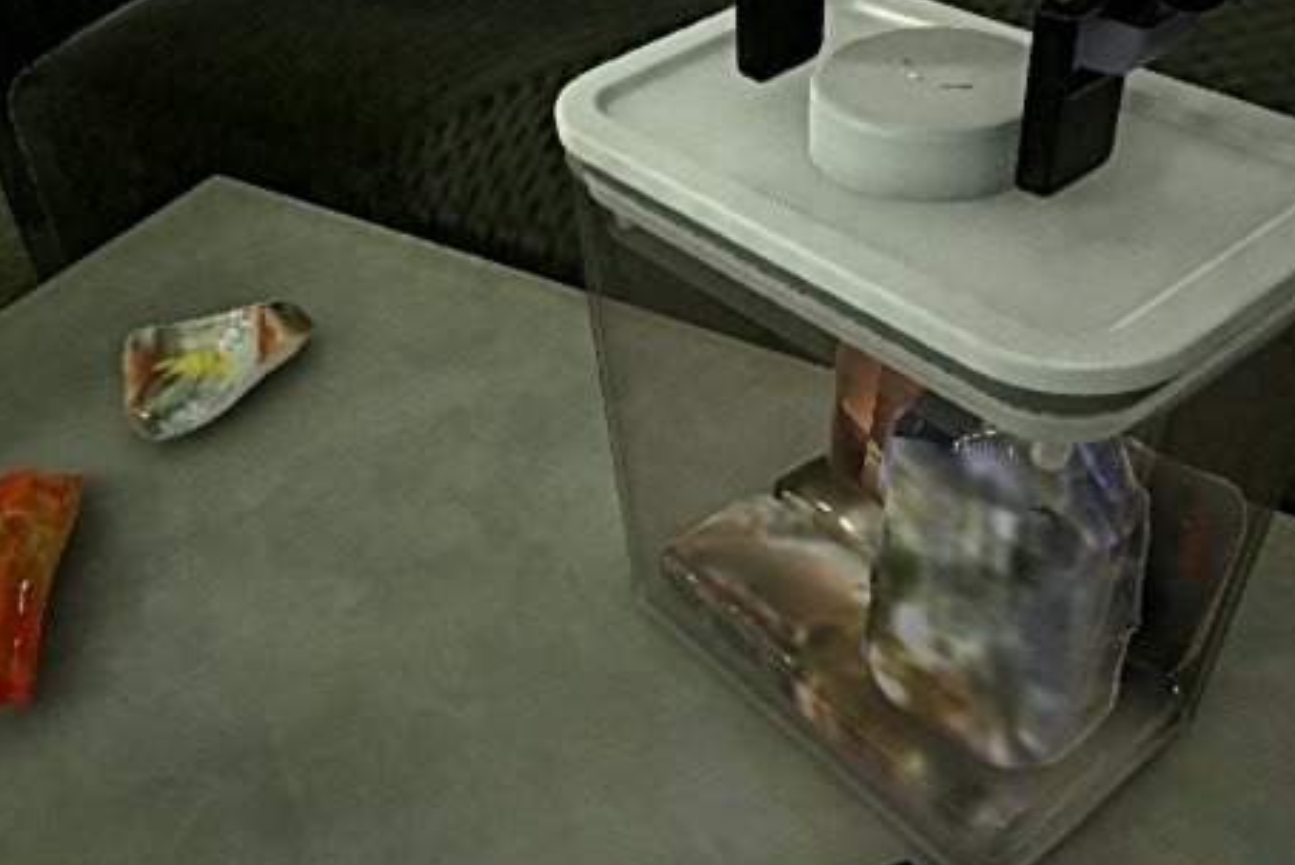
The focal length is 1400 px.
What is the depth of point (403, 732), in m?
0.40
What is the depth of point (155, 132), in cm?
84.2
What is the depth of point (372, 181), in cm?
74.8
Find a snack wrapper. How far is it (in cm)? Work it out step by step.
Pixel: (206, 381)
Endpoints: (125, 389), (290, 354)
Apparent size = √((290 - 125)² + (389 - 354)²) = 169 px
Real size ≈ 6.2 cm
Distance = focal length × real size / apparent size = 1400 × 6.2 / 169 = 51.4 cm
